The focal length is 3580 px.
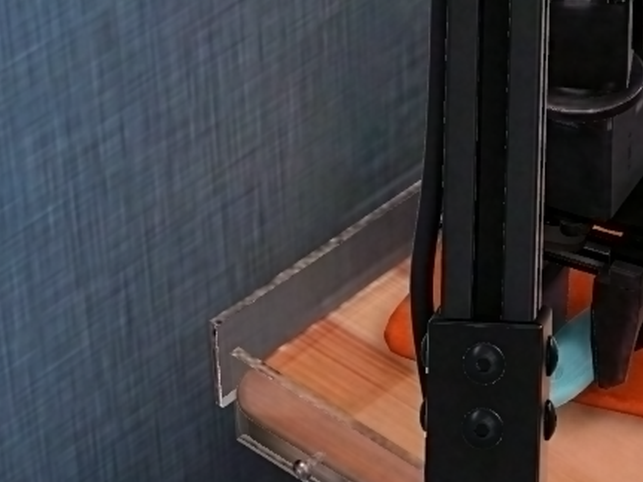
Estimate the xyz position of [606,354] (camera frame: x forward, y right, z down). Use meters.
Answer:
(1.113, 0.088, 0.035)

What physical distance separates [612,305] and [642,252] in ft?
0.065

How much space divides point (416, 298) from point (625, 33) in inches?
11.51

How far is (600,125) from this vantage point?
1.061 m

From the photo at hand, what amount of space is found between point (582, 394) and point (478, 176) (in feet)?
1.249

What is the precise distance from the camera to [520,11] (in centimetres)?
74.5

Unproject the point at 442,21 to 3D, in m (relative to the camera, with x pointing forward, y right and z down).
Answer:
(0.755, 0.026, -0.046)

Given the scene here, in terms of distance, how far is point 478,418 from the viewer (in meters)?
0.755

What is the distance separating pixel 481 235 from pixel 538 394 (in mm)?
36

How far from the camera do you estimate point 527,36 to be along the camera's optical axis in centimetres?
74.6

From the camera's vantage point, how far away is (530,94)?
748mm

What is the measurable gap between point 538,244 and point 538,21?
0.158 feet

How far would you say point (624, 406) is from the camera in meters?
1.126

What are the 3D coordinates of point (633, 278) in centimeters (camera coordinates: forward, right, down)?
(108.8, 9.5, 1.2)

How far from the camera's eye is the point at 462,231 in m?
0.754

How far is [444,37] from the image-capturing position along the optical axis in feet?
2.480

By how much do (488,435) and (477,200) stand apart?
0.163 feet

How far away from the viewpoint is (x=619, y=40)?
104.6 centimetres
